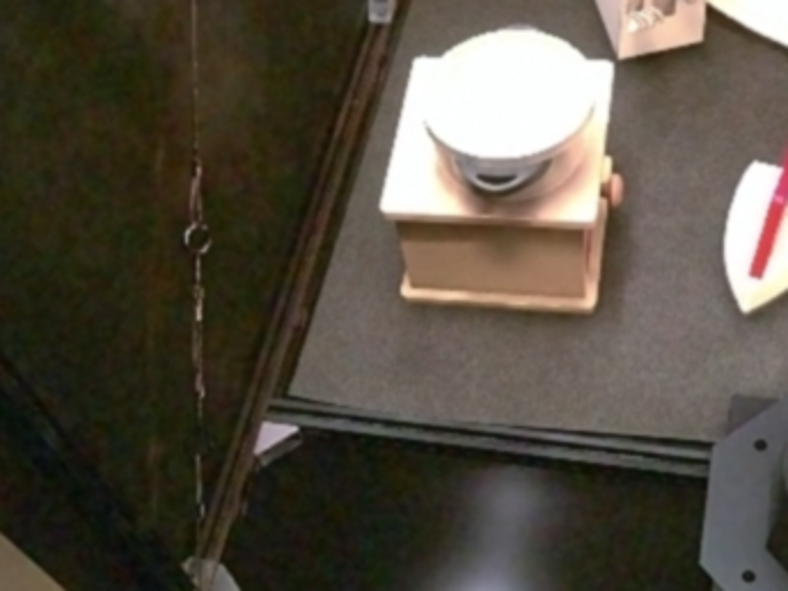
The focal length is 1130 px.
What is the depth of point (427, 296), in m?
0.868
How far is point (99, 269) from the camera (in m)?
0.607
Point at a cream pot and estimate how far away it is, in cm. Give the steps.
Pixel: (502, 83)
Endpoints: (433, 141), (595, 87)
Apparent size = sqrt((595 - 433)**2 + (141 - 87)**2) = 171 px
Actual size ~ 11.5 cm
Depth = focal length * actual size / apparent size = 1130 * 11.5 / 171 = 76.0 cm
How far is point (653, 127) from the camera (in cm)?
93.6
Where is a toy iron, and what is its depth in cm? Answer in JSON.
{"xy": [757, 271], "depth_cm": 81.6}
